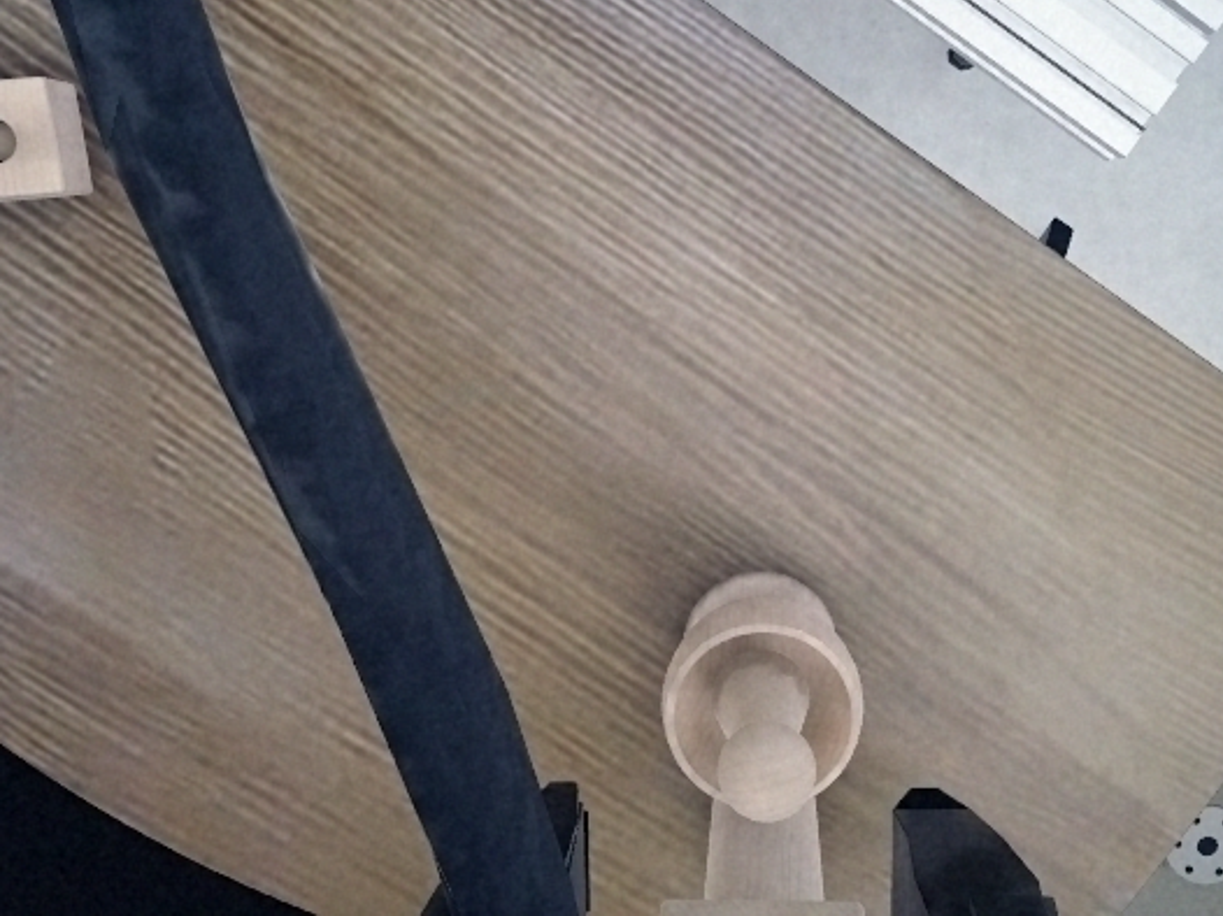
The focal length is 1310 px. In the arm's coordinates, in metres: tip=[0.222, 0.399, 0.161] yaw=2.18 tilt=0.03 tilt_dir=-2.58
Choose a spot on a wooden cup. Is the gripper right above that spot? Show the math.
Wooden cup: pixel (691, 726)
Going straight down, the gripper lands at: (740, 641)
Offset right in the image ~ -0.012 m
Offset up in the image ~ -0.019 m
Image right, in the arm's axes = (cos(yaw), sin(yaw)) = (cos(2.18), sin(2.18)) = (-0.572, 0.820)
Image up, in the arm's axes = (-sin(yaw), cos(yaw)) = (-0.820, -0.572)
Move = offset right * image right + offset up * image up = -0.012 * (-0.572, 0.820) + (-0.019) * (-0.820, -0.572) = (0.022, 0.001) m
Goal = tip + move = (0.222, 0.399) + (0.022, 0.001) = (0.244, 0.400) m
Distance to move = sqrt(0.022**2 + 0.001**2) = 0.022 m
Lined up (within 0.02 m)? 0.022 >= 0.02, so no
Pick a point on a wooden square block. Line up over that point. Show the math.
Wooden square block: pixel (43, 122)
Going straight down, the gripper lands at: (740, 641)
Offset right in the image ~ -0.172 m
Offset up in the image ~ 0.125 m
Image right, in the arm's axes = (cos(yaw), sin(yaw)) = (cos(2.18), sin(2.18)) = (-0.572, 0.820)
Image up, in the arm's axes = (-sin(yaw), cos(yaw)) = (-0.820, -0.572)
Move = offset right * image right + offset up * image up = -0.172 * (-0.572, 0.820) + 0.125 * (-0.820, -0.572) = (-0.004, -0.213) m
Goal = tip + move = (0.222, 0.399) + (-0.004, -0.213) = (0.218, 0.186) m
Distance to move = sqrt((-0.004)**2 + (-0.213)**2) = 0.213 m
Already lined up (within 0.02 m)? 0.213 >= 0.02, so no
